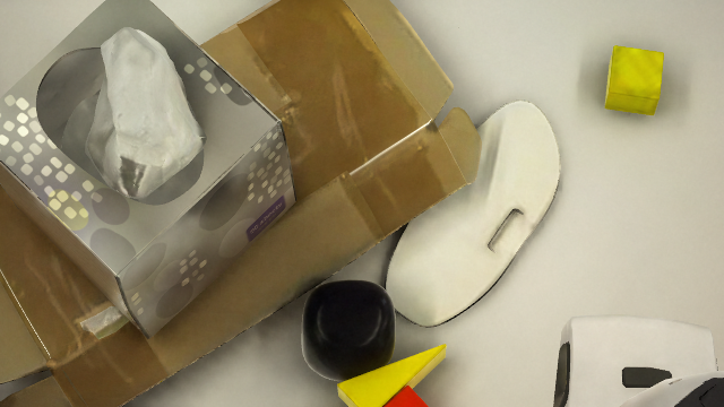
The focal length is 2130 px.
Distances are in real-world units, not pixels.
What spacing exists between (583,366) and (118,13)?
0.329 m

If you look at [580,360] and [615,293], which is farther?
[615,293]

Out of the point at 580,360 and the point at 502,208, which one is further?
the point at 502,208

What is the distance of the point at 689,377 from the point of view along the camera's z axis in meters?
0.775

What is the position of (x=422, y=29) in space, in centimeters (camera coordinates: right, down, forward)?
(3.6, -10.3, 126.6)

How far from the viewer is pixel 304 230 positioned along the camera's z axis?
1.181 m

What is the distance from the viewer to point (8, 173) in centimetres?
105.7

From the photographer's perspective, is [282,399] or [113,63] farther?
[282,399]

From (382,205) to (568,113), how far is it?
13.5 cm

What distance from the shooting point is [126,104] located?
1.023 m

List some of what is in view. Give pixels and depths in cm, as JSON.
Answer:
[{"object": "tissue box", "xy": [174, 149], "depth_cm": 103.9}, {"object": "yellow block", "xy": [632, 63], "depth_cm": 122.6}]

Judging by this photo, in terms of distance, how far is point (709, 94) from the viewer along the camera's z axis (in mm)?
1252

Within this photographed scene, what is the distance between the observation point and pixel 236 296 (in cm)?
117.8

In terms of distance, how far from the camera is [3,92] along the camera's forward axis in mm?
1257

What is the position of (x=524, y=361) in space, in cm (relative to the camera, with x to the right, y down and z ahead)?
(9.2, 8.9, 120.5)

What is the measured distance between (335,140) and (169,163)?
0.167 metres

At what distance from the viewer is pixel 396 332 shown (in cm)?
121.1

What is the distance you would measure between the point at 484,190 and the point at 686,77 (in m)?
0.139
